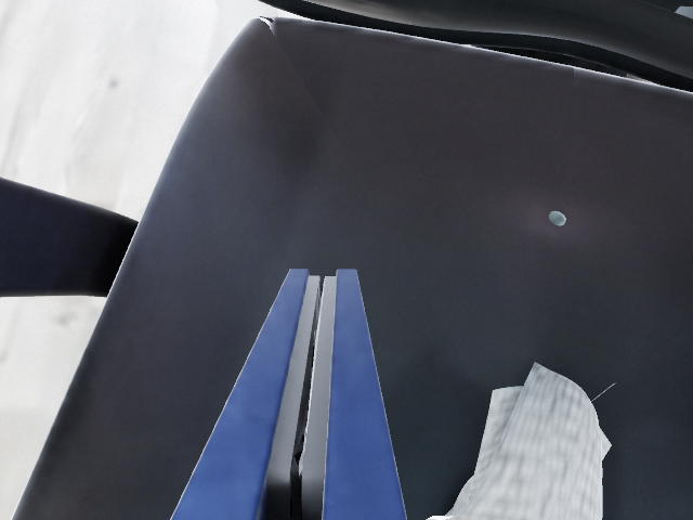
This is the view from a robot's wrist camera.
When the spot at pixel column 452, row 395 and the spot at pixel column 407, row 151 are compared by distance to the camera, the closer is the spot at pixel column 452, row 395.
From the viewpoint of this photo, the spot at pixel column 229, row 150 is 30 centimeters away.
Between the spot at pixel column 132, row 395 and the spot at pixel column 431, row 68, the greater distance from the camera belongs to the spot at pixel column 431, row 68.
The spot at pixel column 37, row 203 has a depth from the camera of 25 centimeters.
